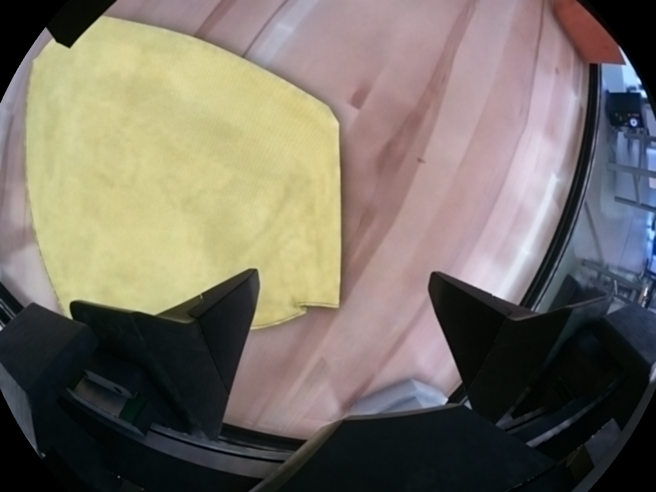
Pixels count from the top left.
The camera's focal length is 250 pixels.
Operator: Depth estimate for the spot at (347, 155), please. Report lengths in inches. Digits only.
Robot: 6
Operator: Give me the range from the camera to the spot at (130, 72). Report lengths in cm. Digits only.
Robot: 10
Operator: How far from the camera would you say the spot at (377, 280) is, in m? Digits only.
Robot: 0.18
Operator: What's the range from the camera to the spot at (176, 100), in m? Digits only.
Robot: 0.11
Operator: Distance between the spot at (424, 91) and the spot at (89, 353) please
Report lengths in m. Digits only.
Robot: 0.21
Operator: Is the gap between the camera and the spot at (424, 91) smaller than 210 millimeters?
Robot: Yes
